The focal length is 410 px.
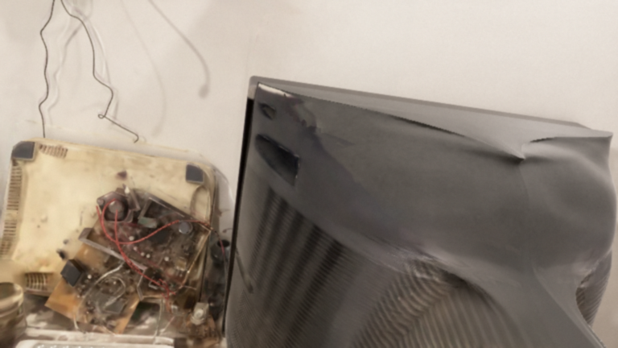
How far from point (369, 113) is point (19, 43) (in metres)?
0.727

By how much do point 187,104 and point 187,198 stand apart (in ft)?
0.641

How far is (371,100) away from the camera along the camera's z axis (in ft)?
2.020

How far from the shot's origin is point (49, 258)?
816 mm

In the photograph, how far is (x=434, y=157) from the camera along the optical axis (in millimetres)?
497

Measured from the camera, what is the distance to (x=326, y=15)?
2.498ft

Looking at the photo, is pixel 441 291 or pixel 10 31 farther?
pixel 10 31

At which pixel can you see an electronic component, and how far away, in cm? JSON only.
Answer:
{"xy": [84, 281], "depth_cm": 77.7}

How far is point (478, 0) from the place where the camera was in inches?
29.12

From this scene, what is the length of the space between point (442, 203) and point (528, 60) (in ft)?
1.560

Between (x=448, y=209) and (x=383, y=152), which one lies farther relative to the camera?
(x=383, y=152)

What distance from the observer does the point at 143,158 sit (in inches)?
32.76

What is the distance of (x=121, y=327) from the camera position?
2.560ft

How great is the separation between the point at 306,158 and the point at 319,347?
245 millimetres

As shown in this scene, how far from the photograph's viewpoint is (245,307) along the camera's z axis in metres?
0.656

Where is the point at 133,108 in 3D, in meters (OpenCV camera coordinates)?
(-0.367, -0.138, 0.850)

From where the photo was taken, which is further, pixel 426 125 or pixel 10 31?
pixel 10 31

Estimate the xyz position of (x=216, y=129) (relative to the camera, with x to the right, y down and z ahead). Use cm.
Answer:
(-19.6, -9.5, 86.1)
